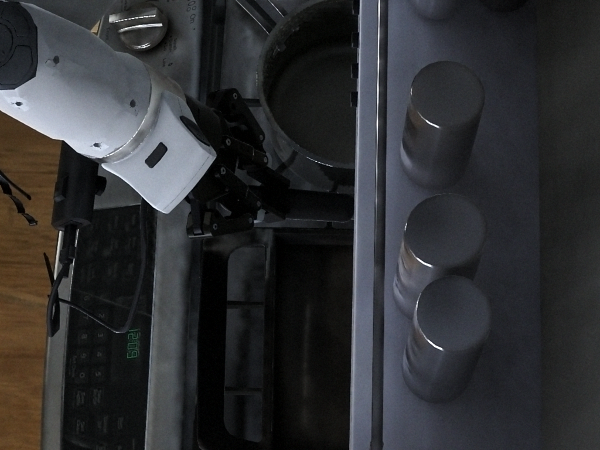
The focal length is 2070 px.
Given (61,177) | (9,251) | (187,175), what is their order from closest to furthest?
(187,175), (61,177), (9,251)

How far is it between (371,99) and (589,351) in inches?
7.88

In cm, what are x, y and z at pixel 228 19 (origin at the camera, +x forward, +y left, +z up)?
(205.4, 7.1, 20.5)

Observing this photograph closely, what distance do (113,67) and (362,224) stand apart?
479 mm

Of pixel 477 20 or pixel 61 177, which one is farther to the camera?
pixel 61 177

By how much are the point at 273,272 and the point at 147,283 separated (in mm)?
131

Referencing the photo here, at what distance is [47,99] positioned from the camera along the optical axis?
1542 millimetres

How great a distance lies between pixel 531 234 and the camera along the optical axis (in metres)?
1.147

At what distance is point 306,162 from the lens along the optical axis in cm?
189.4

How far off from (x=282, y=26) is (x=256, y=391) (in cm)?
33.6

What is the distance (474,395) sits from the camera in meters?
1.118

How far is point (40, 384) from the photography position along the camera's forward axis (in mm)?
2879

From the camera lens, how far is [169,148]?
5.278ft

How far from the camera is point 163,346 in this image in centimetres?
192.8

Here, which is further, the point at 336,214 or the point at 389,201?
the point at 336,214

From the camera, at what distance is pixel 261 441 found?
184.9 centimetres

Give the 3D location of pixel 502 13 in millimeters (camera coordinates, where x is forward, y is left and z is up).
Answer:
(1191, -117, 122)
